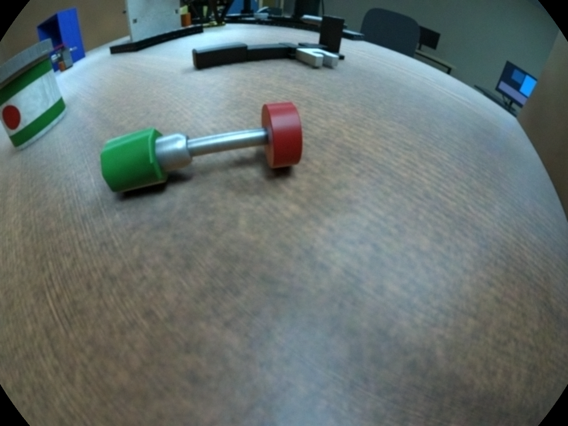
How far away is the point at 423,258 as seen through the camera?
60 mm

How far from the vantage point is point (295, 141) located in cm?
6.5

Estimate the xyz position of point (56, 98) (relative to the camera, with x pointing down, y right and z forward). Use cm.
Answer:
(-9.4, -18.7, 10.2)

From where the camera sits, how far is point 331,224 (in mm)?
66

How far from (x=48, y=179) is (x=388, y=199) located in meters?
0.158

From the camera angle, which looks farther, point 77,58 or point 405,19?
point 405,19

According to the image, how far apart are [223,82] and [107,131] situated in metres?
0.083

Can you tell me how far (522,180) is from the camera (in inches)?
4.03

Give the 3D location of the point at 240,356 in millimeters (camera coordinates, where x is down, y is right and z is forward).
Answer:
(31, -9, 42)

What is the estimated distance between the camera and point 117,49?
293 millimetres

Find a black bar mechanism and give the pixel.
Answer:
(320, 52)

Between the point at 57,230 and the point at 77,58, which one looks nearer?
the point at 57,230

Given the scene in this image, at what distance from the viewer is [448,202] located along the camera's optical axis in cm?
7.7

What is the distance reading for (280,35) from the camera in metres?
0.318

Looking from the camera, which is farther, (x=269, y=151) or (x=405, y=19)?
(x=405, y=19)

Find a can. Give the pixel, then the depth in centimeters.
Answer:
(48,111), 9.7 centimeters

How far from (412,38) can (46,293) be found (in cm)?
201.2

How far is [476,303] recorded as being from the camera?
0.164 feet

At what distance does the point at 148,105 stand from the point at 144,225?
0.098 meters
